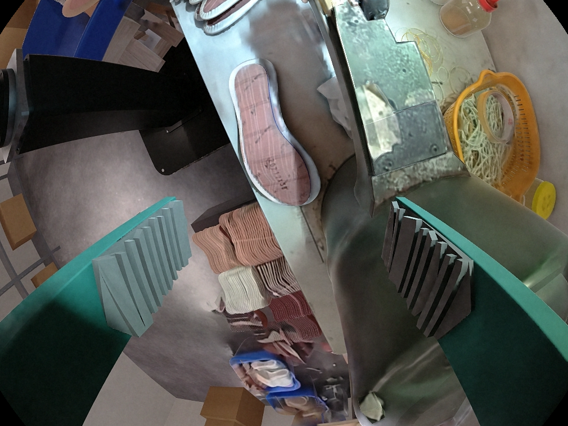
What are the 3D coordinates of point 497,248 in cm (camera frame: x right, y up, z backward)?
(11.0, -1.8, -8.2)

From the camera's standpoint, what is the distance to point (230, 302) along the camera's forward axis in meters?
1.051

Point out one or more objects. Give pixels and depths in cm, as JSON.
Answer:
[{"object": "pink insole", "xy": [258, 132], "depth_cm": 31.8}, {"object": "clear plastic bottle", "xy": [459, 21], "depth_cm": 19.4}]

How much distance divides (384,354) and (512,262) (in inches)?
3.08

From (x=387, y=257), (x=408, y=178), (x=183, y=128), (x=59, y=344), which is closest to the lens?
(x=59, y=344)

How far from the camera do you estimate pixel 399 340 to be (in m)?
0.091

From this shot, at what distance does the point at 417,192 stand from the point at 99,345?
20.8cm

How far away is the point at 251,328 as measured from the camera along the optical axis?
1.295 metres

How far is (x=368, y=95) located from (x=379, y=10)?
78 millimetres

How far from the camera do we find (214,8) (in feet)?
0.775

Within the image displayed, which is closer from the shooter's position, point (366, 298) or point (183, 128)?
point (366, 298)

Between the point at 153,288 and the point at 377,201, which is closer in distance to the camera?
the point at 153,288

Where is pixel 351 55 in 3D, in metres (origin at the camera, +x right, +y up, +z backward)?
(0.051, 0.119, -0.141)

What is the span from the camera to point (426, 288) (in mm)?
48

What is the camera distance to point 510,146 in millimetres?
265

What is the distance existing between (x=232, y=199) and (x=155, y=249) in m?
1.191

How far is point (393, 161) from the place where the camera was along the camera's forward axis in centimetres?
16.6

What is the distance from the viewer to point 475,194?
132 mm
